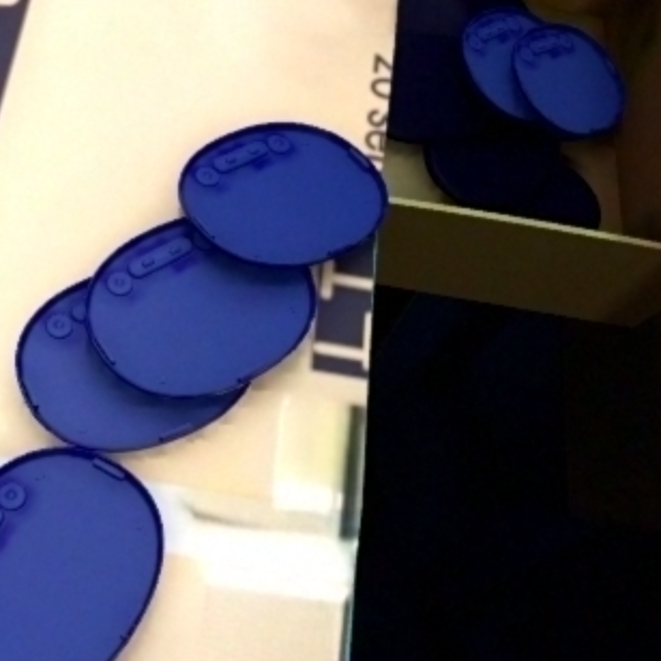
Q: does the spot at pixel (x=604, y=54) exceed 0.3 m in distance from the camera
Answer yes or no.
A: Yes.
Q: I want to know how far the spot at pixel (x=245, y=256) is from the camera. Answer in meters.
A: Approximately 0.334 m.
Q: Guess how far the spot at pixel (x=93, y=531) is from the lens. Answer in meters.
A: Approximately 0.290 m.
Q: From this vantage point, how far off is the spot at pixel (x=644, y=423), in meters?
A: Approximately 0.707 m.
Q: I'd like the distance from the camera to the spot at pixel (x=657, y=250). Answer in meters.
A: Approximately 0.451 m.
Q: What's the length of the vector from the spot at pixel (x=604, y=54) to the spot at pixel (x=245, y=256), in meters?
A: Approximately 0.325 m.
